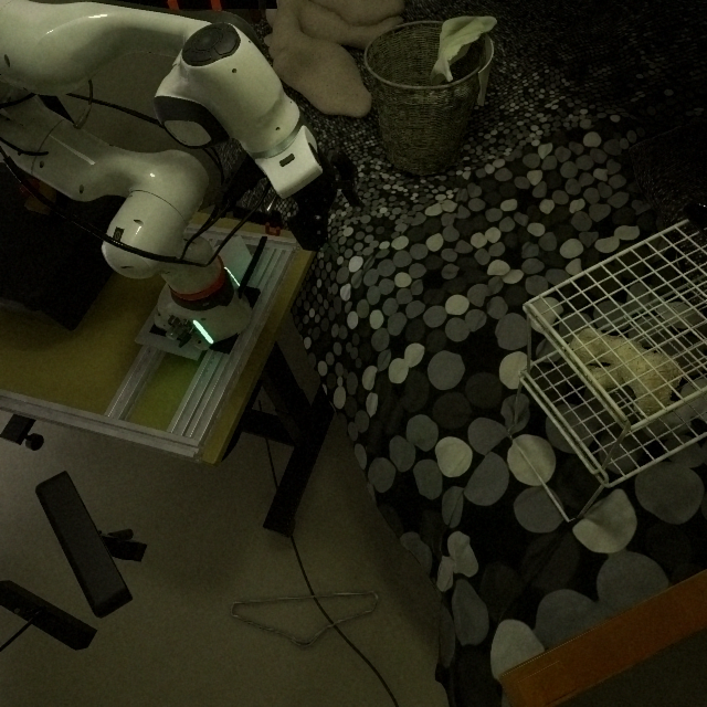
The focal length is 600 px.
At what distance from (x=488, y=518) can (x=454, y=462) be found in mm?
127

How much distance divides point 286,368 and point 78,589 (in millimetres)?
1107

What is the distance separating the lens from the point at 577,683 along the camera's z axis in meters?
0.83

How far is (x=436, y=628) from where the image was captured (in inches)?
68.07

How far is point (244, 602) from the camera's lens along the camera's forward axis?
72.42 inches

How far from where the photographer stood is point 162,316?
4.396ft

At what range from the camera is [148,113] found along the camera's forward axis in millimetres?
2264

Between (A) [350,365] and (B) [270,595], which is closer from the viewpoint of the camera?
(A) [350,365]

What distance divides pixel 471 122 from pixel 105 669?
6.289ft

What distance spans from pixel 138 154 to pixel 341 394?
71.1 cm

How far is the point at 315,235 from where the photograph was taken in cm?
88.6

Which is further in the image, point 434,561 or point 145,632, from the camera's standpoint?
point 145,632

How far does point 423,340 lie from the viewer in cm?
130.6

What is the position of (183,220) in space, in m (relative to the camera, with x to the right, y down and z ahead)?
(-0.295, -0.231, 1.044)

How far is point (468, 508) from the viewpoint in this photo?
3.772ft

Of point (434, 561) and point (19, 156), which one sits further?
point (434, 561)

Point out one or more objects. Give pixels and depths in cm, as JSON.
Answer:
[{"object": "cloth", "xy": [460, 30], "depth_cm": 133.8}, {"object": "hanger", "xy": [278, 599], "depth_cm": 182.8}, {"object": "white wire shelf rack", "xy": [604, 482], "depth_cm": 92.5}, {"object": "wicker basket", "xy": [435, 139], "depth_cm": 142.3}]

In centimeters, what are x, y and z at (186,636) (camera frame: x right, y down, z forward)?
(-50.8, 86.1, 182.5)
